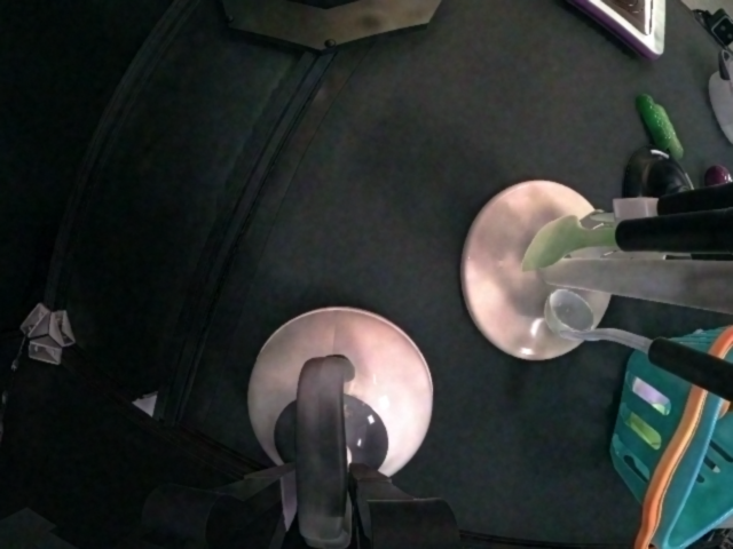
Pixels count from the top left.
Q: Q: lateral offset of the green toy vegetable at (x=655, y=119) from the end effector's fingertips.
A: Right: 0.291 m
Q: Q: lateral offset of the kitchen utensil at (x=566, y=308) from the end effector's fingertips.
A: Right: 0.159 m
Q: How much do I need to move up or down, in my own frame, to center the gripper on the kitchen utensil at (x=566, y=308)?
A: Up: 0.072 m
Q: Depth reading at the kitchen utensil at (x=566, y=308)?
A: 0.211 m
Q: If I'm looking through this camera, how far away is the green toy vegetable at (x=655, y=119)?
A: 0.212 m
